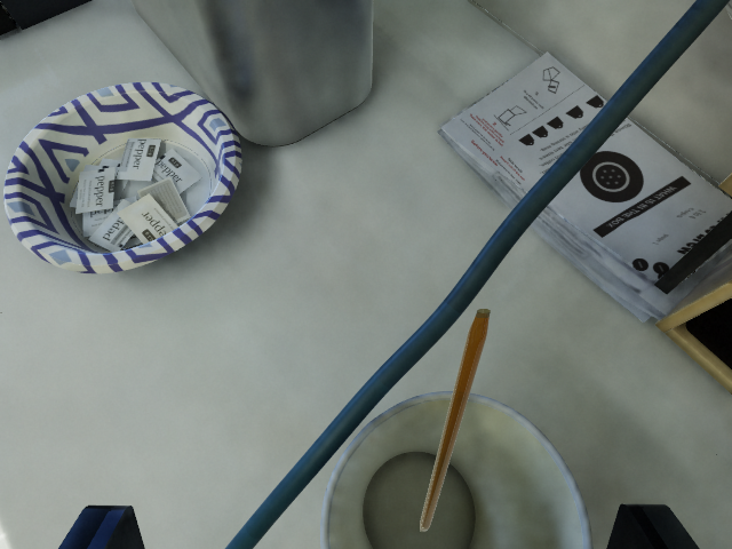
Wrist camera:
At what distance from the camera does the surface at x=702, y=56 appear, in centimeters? I'd say 30.4 centimeters.
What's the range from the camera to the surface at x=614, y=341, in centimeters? The camera is 29.7 centimeters from the surface at x=614, y=341.
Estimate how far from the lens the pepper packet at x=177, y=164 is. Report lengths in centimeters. Roughly 34.5 centimeters from the viewpoint.
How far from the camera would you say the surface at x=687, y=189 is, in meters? That's 0.338 meters.
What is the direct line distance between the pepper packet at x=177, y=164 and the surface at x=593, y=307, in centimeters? Somewhere around 31.0 centimeters.
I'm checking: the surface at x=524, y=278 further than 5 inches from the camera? yes
